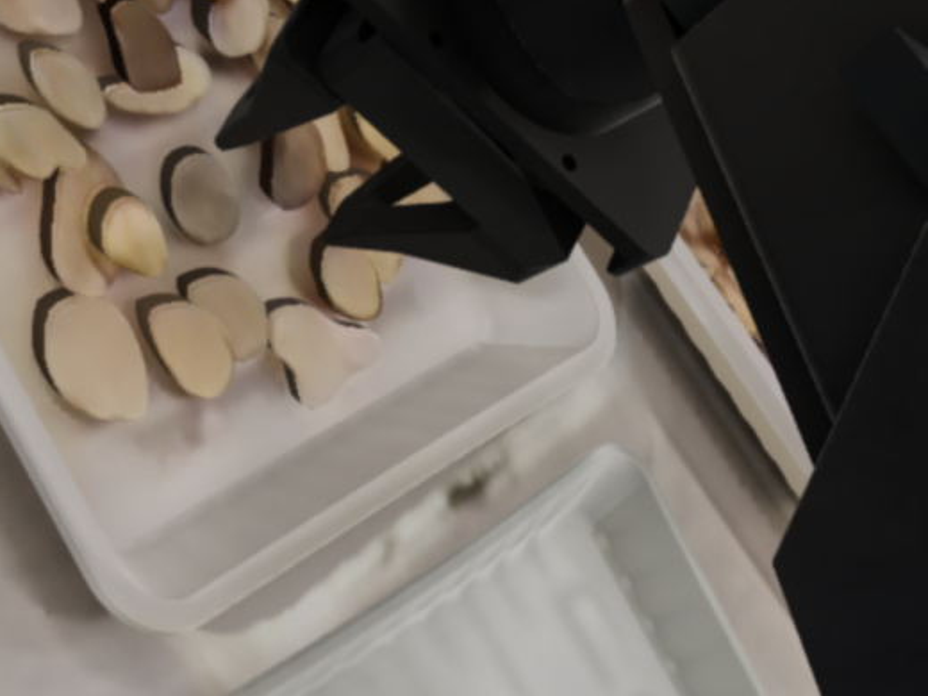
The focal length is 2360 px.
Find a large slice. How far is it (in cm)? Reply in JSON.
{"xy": [209, 186], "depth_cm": 59.7}
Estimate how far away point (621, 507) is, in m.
0.633
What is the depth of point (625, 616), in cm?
62.9
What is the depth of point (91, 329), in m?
0.553
